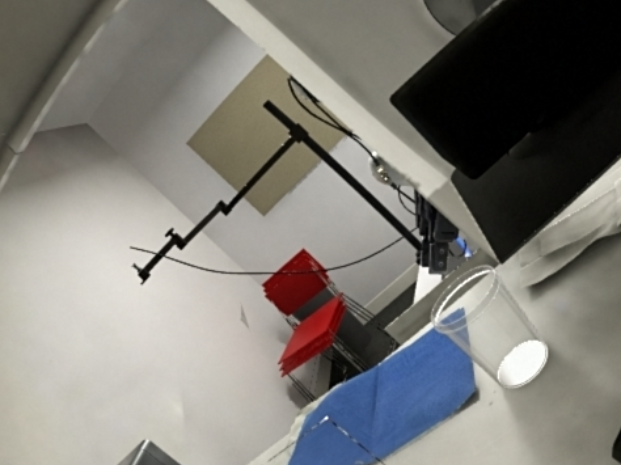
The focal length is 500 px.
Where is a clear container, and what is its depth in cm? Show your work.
Location: (505, 359)
Endpoints: (467, 356), (518, 305)
Span in the image = √((518 − 467)² + (356 − 305)²) = 72 px
True span ≈ 8.4 cm
Depth = focal length × true span / span in the image = 500 × 8.4 / 72 = 58.3 cm
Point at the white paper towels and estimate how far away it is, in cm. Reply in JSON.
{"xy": [531, 262], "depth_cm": 74.0}
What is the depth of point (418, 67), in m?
0.327
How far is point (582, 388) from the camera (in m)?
0.474
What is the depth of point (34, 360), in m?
1.759
